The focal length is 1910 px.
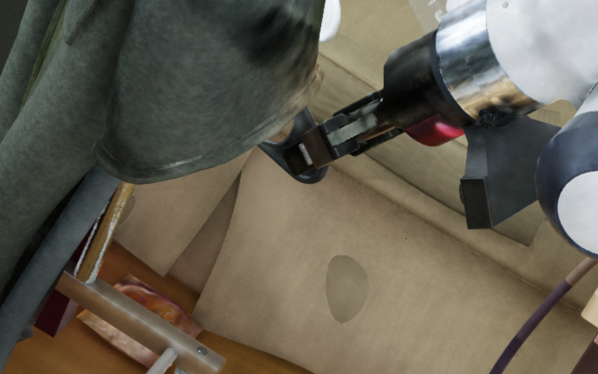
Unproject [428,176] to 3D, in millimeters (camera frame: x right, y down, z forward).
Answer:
(142, -12, 2102)

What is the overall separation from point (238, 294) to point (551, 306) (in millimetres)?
850

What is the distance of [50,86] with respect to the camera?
108.7cm

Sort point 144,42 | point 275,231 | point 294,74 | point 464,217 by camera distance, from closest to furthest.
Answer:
point 144,42 < point 294,74 < point 464,217 < point 275,231

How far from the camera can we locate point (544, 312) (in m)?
1.518

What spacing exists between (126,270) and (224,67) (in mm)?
1473

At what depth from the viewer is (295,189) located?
7.341 feet

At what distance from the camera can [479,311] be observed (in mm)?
2211

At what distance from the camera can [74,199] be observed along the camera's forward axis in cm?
115.5

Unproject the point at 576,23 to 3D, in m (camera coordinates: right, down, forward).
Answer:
(0.176, -0.103, 1.208)

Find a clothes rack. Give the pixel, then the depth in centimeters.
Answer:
(187,354), 212.3 centimeters

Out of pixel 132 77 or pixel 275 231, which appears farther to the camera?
pixel 275 231

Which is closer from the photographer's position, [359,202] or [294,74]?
[294,74]

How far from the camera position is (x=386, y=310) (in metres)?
2.272

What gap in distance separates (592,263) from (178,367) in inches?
29.70

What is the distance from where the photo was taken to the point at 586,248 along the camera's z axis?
1191 mm

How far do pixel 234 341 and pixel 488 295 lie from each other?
0.351m

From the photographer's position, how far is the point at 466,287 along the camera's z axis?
2.203 metres
